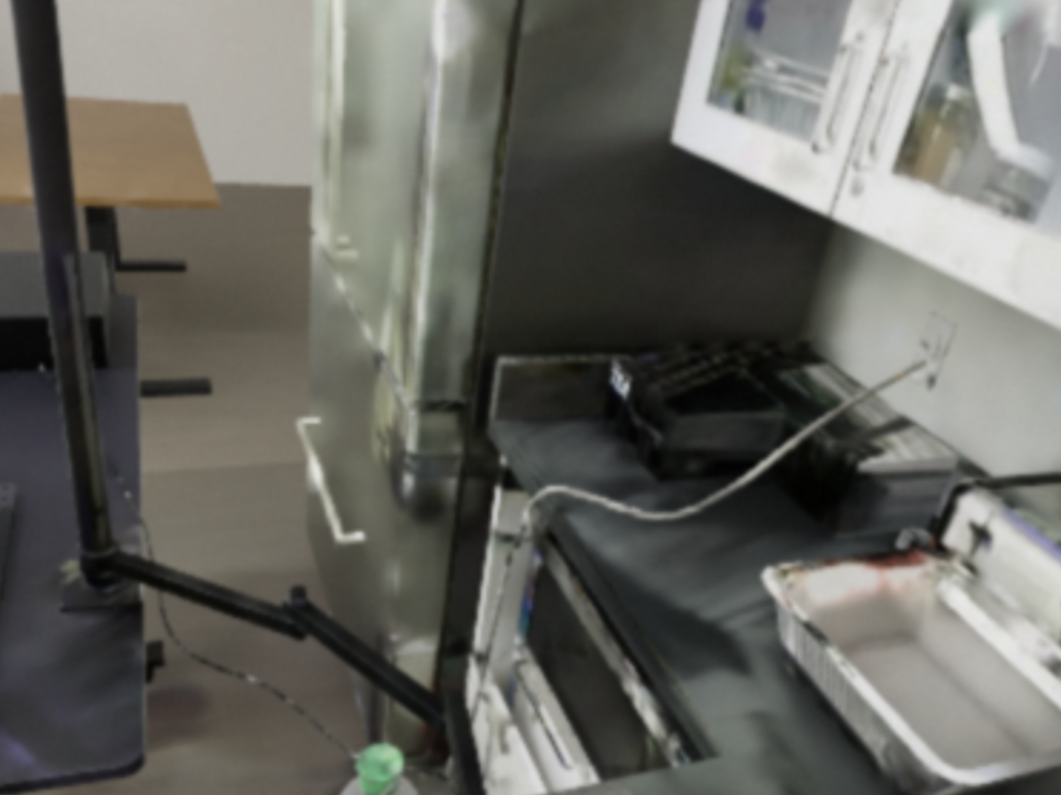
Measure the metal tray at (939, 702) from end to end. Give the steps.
Real size ≈ 32.9 cm
Opposite edges: (787, 563), (1040, 774)
Size in the image = √((1040 − 787)² + (774 − 563)²) = 329 px
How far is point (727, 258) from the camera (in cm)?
151.6
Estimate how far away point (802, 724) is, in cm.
100.2
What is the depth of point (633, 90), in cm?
131.3
